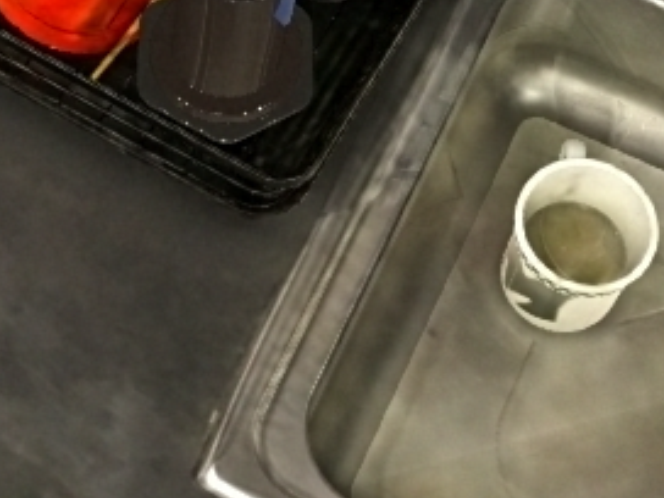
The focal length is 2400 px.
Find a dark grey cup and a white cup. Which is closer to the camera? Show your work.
Dark grey cup: pixel (235, 40), depth ~ 125.5 cm
White cup: pixel (570, 289), depth ~ 140.1 cm
Depths: 125.5 < 140.1
Closer: dark grey cup
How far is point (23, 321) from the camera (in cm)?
132.5
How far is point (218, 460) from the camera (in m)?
1.289
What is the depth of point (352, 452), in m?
1.430
